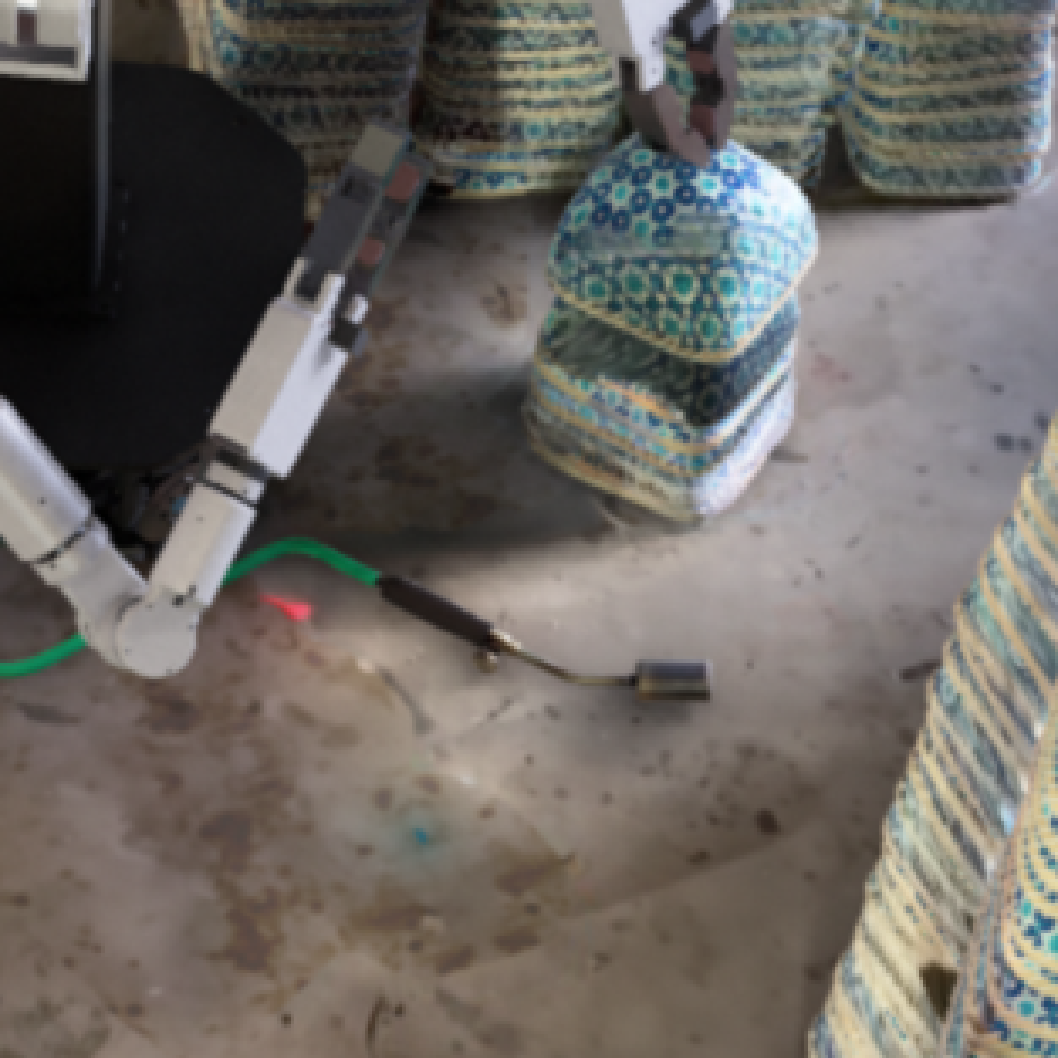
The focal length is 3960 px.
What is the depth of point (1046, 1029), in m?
2.768
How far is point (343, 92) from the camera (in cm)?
401.1
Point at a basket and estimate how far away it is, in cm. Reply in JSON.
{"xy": [728, 228], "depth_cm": 367.4}
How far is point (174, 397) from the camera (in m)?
3.649
